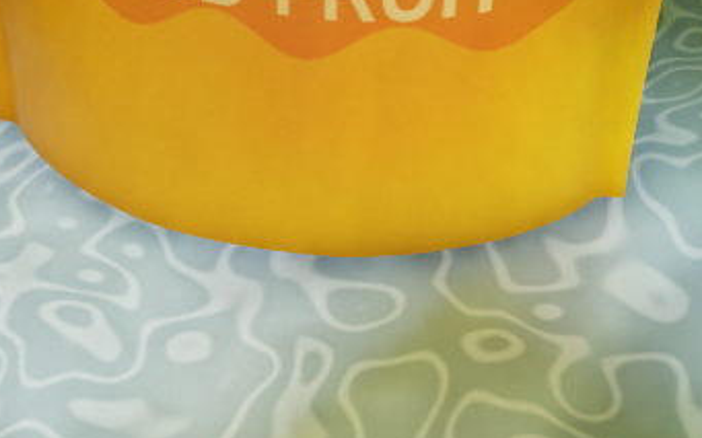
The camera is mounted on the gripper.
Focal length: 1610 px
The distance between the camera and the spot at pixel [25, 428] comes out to 10 in.
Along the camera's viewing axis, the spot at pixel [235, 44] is 10 in out.
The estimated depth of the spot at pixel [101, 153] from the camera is 11 in.
